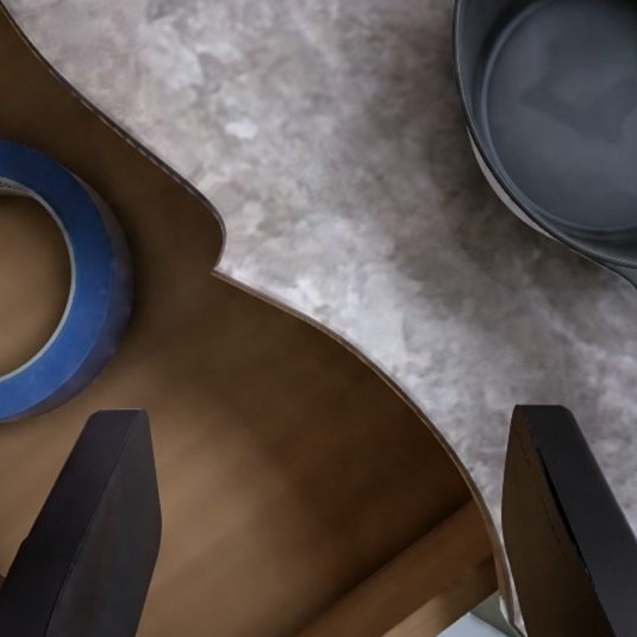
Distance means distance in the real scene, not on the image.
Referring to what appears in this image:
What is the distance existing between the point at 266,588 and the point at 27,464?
10.7 centimetres

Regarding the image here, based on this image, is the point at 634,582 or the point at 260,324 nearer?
the point at 634,582

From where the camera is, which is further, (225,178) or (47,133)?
(47,133)

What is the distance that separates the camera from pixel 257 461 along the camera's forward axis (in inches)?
11.85

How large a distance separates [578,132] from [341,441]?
154mm

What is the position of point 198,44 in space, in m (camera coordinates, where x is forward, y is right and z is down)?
(0.204, -0.032, -0.073)

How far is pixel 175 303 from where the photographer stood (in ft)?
1.010

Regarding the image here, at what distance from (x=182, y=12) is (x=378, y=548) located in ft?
0.662

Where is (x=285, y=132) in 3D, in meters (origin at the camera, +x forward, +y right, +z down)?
(0.201, -0.009, -0.049)

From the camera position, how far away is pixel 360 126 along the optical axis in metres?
0.199

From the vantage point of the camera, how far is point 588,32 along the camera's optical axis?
0.193 meters

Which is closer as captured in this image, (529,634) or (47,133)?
(529,634)

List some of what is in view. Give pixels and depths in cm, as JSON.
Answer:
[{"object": "blue tape roll", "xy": [73, 347], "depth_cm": 28.3}]

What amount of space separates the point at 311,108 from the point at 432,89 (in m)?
0.032

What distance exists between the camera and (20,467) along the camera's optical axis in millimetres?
309

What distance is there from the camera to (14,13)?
209 mm

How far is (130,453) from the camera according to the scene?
87 mm

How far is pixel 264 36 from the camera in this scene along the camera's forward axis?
0.203m
